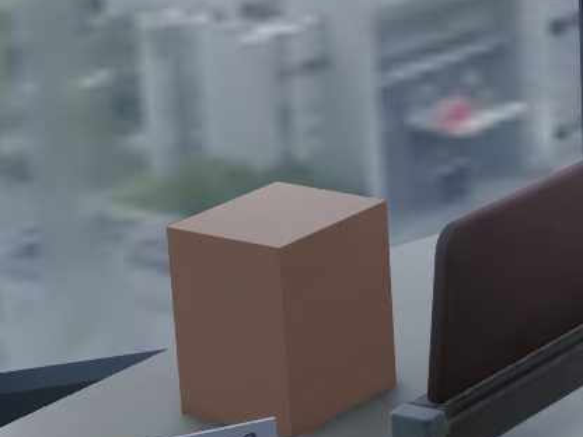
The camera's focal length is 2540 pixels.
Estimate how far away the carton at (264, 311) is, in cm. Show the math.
True size ≈ 25.7 cm
Endpoints: (174, 316), (392, 305)
Apparent size = √((392 - 174)² + (316 - 305)²) = 218 px
Depth = focal length × true size / apparent size = 2540 × 25.7 / 218 = 299.4 cm
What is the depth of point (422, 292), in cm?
334.2
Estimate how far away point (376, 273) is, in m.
2.96
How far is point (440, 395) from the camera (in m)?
2.57
